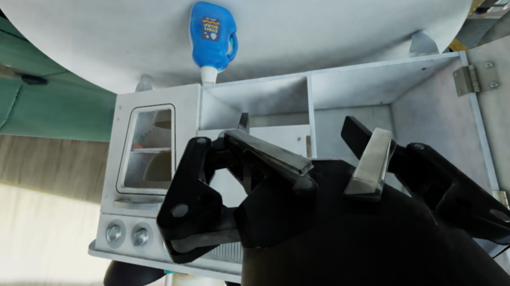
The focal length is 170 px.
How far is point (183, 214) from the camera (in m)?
0.064
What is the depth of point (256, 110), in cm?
60.0
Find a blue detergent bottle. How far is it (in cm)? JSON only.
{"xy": [219, 30], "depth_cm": 26.3}
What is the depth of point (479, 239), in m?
0.069
